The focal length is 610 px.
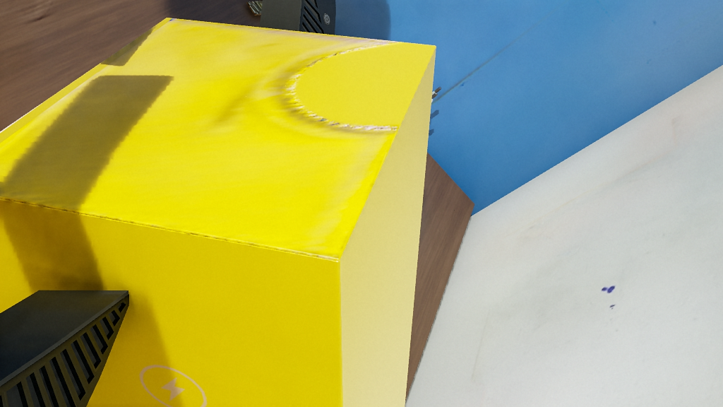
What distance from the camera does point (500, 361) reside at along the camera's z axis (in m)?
0.508

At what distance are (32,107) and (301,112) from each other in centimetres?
31.9

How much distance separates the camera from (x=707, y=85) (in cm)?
62.1

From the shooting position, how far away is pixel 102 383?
215 mm

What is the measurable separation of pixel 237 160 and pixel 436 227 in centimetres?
55.7

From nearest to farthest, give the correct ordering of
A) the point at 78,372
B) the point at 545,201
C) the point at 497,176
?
the point at 78,372 → the point at 545,201 → the point at 497,176

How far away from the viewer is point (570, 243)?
0.576 metres

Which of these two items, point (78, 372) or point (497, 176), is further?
point (497, 176)

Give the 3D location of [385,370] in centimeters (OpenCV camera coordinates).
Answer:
(1.0, 7.3, 26.7)

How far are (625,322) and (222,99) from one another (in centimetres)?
34.2

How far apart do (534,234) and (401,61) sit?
0.450 m

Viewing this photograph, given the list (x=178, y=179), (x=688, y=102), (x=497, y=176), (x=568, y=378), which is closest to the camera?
(x=178, y=179)

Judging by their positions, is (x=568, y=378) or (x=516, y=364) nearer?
(x=568, y=378)

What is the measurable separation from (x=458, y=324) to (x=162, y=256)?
0.485 m

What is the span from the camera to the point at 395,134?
19.4 cm

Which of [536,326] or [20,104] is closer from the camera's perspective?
[20,104]

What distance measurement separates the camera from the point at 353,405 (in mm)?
202

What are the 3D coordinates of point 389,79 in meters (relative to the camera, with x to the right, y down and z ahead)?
(0.010, -0.046, 0.225)

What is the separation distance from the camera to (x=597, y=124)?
0.710m

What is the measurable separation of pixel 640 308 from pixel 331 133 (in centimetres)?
32.8

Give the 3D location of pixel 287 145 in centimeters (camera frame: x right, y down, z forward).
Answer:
(-2.3, -1.8, 18.9)

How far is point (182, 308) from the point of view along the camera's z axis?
176mm

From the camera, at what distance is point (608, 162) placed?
0.651 m
